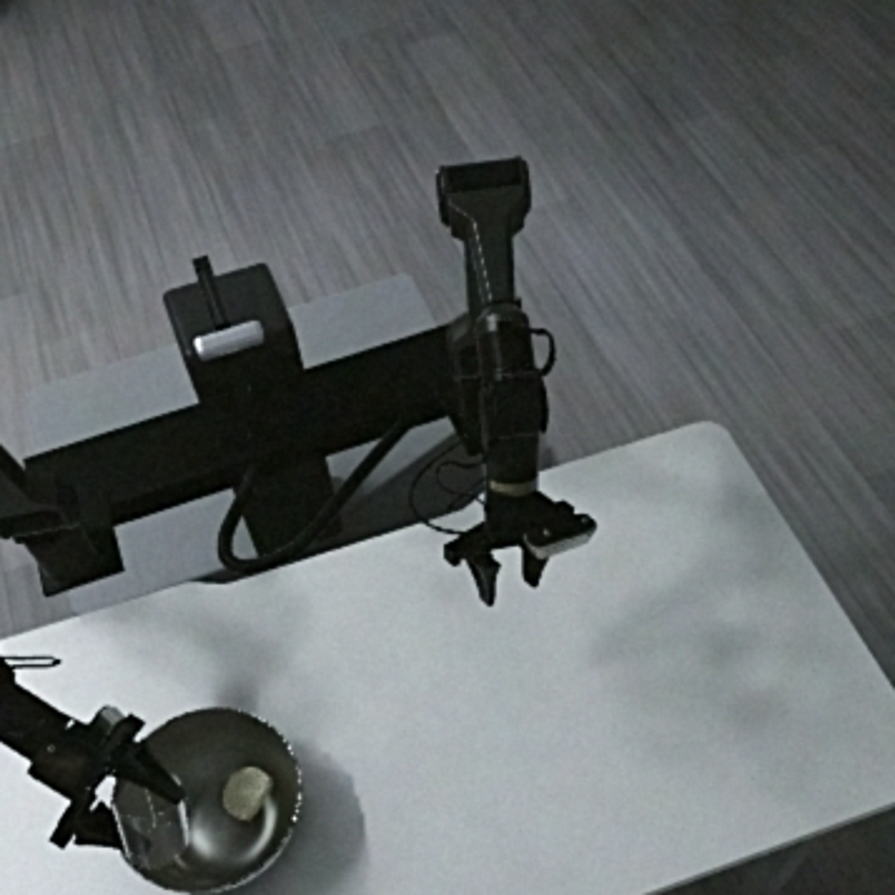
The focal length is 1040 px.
Operator: Does the clear container at pixel (146, 821) stretch wider than 60 mm?
Robot: Yes.
Operator: How far off is the clear container at pixel (146, 821) from whoever took this picture? Give it in millimetres. Tell me briefly.
Robot: It's 1013 mm away.
